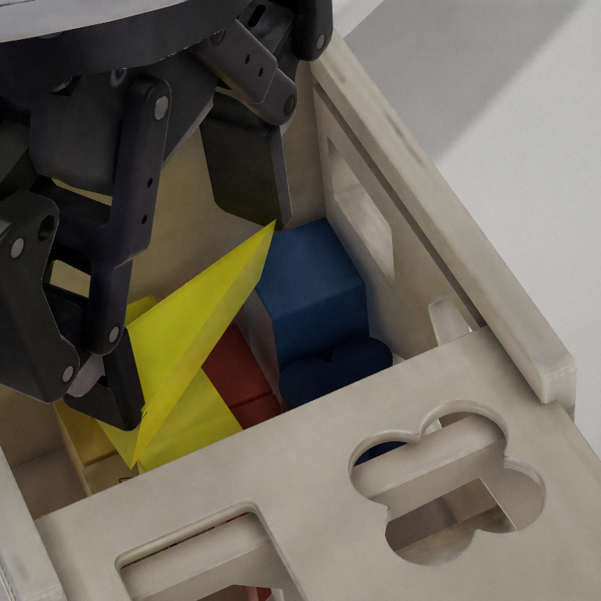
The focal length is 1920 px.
What's the distance from my viewpoint to the yellow block at (174, 356) in mm?
487
How far is the spot at pixel (230, 498) from where the picture was taken in mm?
448
distance from camera to the spot at pixel (193, 257) in mm?
567
Give me the depth of the spot at pixel (541, 358). (Unit: mm)
452
